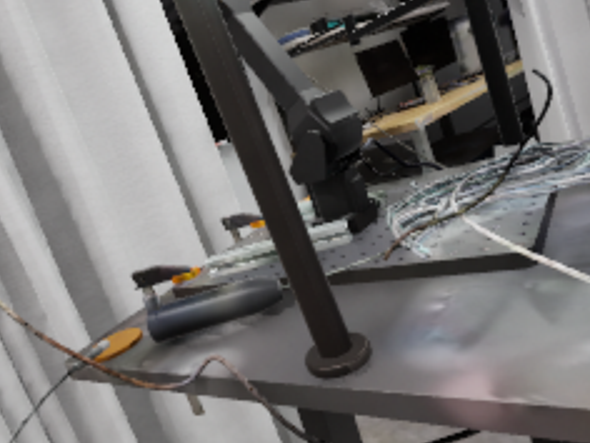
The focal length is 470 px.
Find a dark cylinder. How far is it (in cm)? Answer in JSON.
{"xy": [246, 306], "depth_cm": 49.0}
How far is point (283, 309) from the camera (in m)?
0.494
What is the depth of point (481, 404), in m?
0.266
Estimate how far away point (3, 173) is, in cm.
95.5
